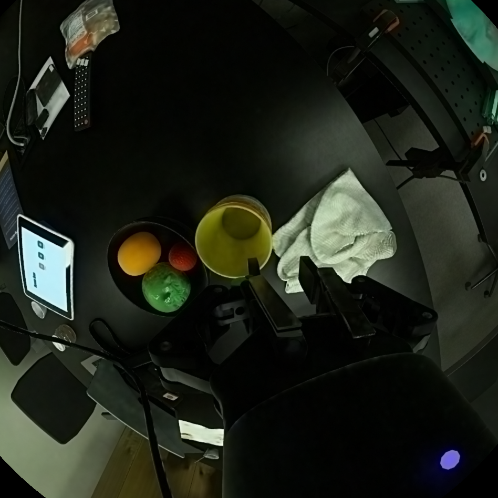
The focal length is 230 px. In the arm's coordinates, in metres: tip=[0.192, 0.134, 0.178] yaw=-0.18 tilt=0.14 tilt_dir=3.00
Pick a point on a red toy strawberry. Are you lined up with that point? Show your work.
Red toy strawberry: pixel (185, 257)
Going straight down, the gripper lands at: (273, 217)
Error right in the picture ≈ -0.127 m
Error up in the picture ≈ -0.044 m
Picture right, in the arm's axes = (cos(yaw), sin(yaw)) = (cos(-0.18), sin(-0.18)) = (0.984, -0.179)
Picture up, in the arm's axes = (-sin(yaw), cos(yaw)) = (0.179, 0.984)
Move = error right × picture right + error up × picture up = -0.127 × (0.984, -0.179) + (-0.044) × (0.179, 0.984) = (-0.133, -0.021) m
New position = tip + move = (0.192, 0.134) + (-0.133, -0.021) = (0.059, 0.113) m
Length of the move = √((-0.133)² + (-0.021)²) = 0.135 m
Lined up (within 0.02 m)? 0.135 ≥ 0.02, so no
